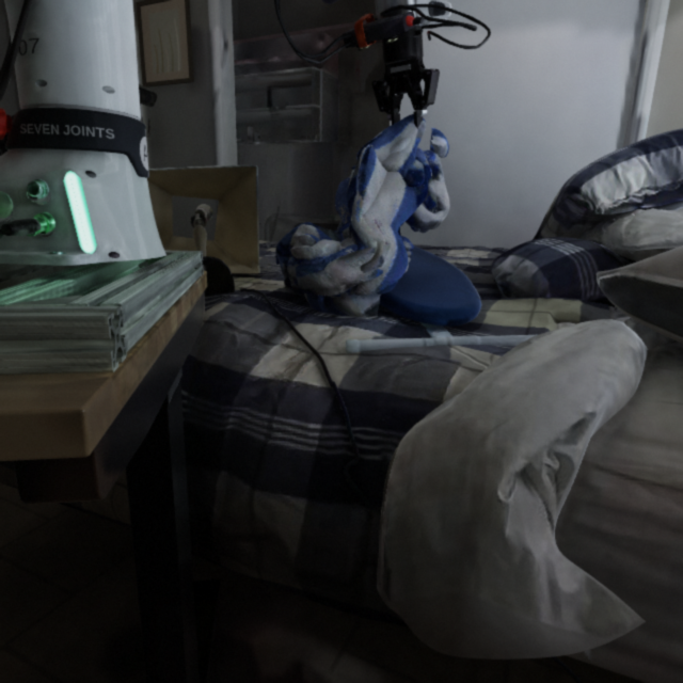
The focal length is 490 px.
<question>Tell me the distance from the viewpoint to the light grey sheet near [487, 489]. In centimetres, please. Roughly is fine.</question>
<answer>42 centimeters, roughly.</answer>
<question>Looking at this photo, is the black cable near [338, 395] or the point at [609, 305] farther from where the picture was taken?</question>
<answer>It's the point at [609, 305].</answer>
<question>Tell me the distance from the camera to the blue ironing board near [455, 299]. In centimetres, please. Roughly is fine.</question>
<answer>It's roughly 87 centimeters from the lens.</answer>
